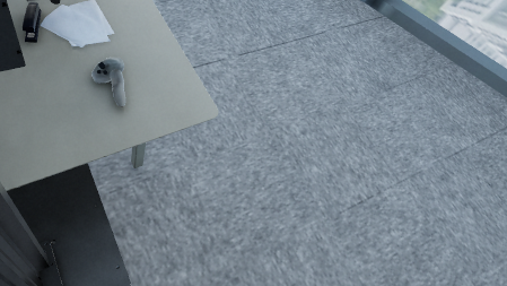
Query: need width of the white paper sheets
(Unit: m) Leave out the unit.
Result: 0.161
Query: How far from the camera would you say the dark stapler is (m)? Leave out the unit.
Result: 1.044
